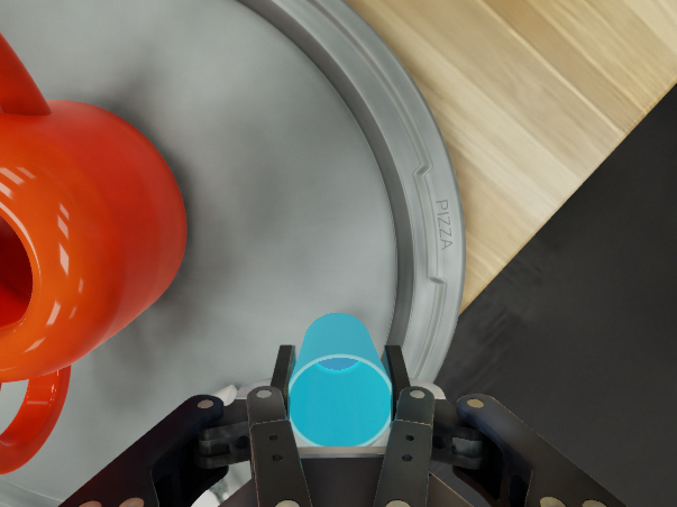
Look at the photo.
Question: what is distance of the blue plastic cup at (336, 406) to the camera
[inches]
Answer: approximately 8.1 in

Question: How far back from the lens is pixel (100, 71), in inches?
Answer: approximately 8.4 in

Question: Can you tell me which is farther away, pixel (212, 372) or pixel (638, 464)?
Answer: pixel (638, 464)

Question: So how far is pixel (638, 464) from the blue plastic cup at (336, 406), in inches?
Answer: approximately 50.1 in

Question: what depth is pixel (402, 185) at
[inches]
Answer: approximately 8.7 in

